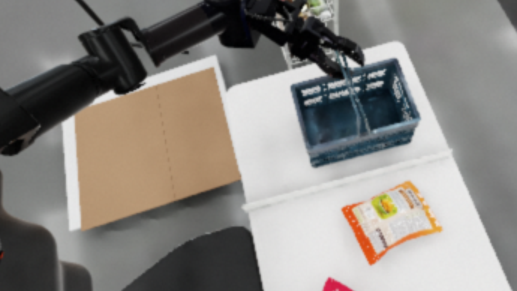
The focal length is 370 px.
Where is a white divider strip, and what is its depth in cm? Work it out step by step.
Position in the image: (339, 182)
Endpoints: (244, 209), (449, 153)
Size in pixels = sqrt((449 - 244)^2 + (209 - 153)^2) = 213 px
Actual size ≈ 59.6 cm
Depth = focal length * actual size / size in pixels = 370 * 59.6 / 213 = 103.5 cm
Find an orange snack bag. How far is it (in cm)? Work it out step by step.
Position in the image: (396, 219)
Endpoints: (355, 236), (426, 202)
Size in pixels = sqrt((426 - 355)^2 + (236 - 202)^2) = 79 px
Actual size ≈ 21.5 cm
Depth = focal length * actual size / size in pixels = 370 * 21.5 / 79 = 100.7 cm
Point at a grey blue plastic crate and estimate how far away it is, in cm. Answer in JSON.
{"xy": [340, 125], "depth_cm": 112.6}
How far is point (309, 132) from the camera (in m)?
1.127
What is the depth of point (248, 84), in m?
1.218
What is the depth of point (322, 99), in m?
1.123
